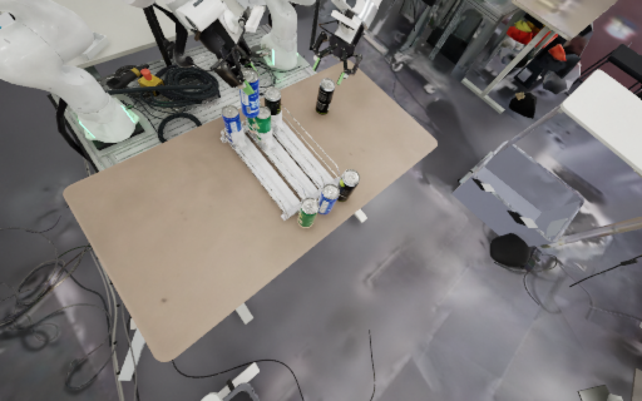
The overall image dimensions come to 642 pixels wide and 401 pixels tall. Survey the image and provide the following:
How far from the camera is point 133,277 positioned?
657 mm

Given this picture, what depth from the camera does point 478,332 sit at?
1635 mm

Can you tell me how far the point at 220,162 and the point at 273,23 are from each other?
2.294ft

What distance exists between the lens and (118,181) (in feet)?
2.476

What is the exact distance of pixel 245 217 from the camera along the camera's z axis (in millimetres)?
774

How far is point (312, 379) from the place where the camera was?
138.0 cm

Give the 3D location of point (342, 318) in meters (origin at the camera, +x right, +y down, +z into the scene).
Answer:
(0.137, 0.742, 1.532)

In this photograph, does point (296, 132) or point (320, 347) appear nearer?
point (296, 132)

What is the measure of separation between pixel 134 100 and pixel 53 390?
4.748 ft

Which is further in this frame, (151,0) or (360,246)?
(360,246)

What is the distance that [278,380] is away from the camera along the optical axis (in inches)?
53.22

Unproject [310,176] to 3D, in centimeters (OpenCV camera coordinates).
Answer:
(-3.8, -8.6, 86.3)

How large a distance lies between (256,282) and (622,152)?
6.269ft

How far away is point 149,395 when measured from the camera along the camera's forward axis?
123.9cm

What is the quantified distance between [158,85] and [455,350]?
219.0cm

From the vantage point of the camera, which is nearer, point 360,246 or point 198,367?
point 198,367

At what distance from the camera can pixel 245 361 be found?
136.1 cm
